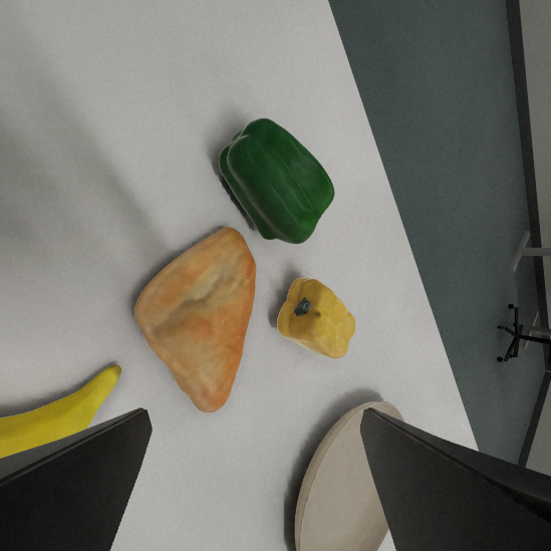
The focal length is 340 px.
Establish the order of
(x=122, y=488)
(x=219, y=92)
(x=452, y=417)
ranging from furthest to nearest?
1. (x=452, y=417)
2. (x=219, y=92)
3. (x=122, y=488)

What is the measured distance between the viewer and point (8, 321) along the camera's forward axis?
0.192m

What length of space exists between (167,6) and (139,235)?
0.535 feet

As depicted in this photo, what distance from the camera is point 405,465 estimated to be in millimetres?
82

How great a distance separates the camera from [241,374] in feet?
1.020

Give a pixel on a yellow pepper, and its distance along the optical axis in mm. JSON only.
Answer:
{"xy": [327, 325], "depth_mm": 300}

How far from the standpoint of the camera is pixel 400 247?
48.8cm

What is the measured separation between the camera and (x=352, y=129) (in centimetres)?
39.2

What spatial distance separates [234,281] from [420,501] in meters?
0.201

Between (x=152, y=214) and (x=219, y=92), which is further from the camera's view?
(x=219, y=92)

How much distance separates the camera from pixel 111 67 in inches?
8.61

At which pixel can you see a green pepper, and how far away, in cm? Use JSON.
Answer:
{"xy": [261, 185], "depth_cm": 23.9}

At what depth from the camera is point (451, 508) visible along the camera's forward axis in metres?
0.064

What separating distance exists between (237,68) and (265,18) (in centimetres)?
5.9

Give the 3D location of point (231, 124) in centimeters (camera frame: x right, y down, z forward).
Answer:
(-3.7, -12.5, 28.3)

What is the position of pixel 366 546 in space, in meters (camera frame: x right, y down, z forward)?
(0.123, 0.366, 0.455)

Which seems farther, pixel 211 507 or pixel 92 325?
pixel 211 507

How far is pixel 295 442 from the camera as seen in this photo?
369mm

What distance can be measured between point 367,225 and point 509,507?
1.309ft
